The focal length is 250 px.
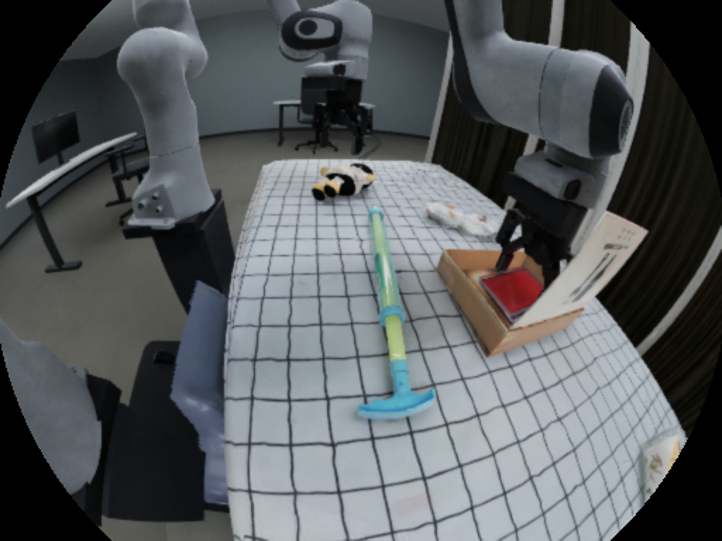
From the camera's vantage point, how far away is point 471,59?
0.520 ft

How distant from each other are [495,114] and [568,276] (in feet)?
0.561

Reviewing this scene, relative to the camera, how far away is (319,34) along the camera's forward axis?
11.87 inches

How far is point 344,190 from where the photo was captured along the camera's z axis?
0.558 metres

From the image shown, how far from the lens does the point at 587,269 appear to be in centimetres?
18.9

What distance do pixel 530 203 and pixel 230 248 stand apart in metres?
0.655

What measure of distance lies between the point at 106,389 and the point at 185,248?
0.367 m

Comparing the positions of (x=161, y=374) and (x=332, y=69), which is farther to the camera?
(x=161, y=374)

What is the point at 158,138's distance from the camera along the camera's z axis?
31.2 cm

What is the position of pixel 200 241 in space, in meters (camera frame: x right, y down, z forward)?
(-0.332, -0.060, 0.452)

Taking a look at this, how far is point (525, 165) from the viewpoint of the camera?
205 mm

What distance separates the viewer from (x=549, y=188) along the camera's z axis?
0.186m

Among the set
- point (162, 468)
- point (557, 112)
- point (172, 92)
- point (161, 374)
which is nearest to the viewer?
point (557, 112)

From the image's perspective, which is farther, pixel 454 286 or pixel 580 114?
pixel 454 286

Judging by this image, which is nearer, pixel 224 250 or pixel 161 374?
pixel 224 250

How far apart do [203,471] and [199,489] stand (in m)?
0.041

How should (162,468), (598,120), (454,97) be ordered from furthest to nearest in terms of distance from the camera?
(454,97) > (162,468) > (598,120)

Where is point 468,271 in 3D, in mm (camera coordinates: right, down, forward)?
(185, 1, 408)

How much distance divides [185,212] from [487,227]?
0.626 meters

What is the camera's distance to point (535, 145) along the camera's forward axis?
2.671 feet

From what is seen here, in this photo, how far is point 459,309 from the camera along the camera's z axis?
338 millimetres

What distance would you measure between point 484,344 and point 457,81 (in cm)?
29.9

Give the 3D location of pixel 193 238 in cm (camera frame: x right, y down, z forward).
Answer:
(-34.7, -6.6, 44.5)
